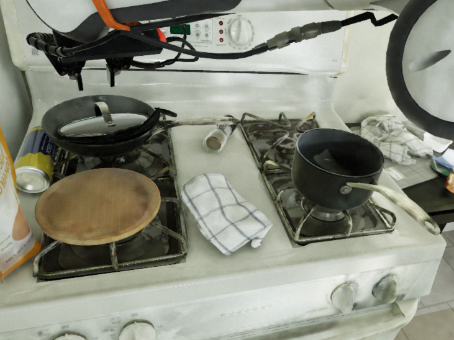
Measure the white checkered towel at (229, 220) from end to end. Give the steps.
Real size ≈ 16.5 cm
Edge pixels: (188, 181), (256, 246)
Apparent size = √((256 - 188)² + (246 - 181)²) = 94 px
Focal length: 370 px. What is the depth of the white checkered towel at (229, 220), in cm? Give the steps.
Distance = focal length × real size / apparent size = 370 × 16.5 / 94 = 64.9 cm
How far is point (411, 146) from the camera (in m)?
1.25
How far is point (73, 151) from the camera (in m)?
0.66
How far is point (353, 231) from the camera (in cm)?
71.8
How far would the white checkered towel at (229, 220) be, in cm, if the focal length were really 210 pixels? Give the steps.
Distance = focal length × real size / apparent size = 210 × 16.5 / 94 = 36.9 cm
